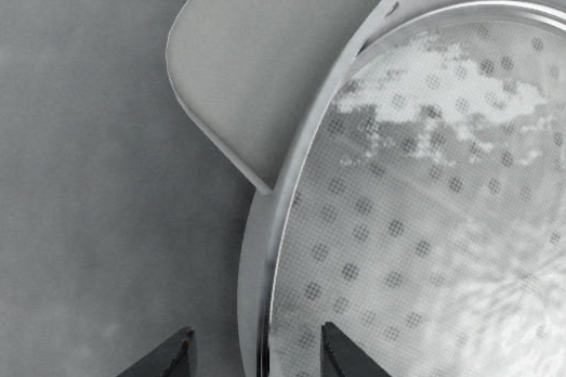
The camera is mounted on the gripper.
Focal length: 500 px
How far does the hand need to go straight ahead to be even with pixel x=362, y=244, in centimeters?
5.9
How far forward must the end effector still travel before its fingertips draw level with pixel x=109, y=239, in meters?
0.054
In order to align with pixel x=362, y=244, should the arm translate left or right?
right
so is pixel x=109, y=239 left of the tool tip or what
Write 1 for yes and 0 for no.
1
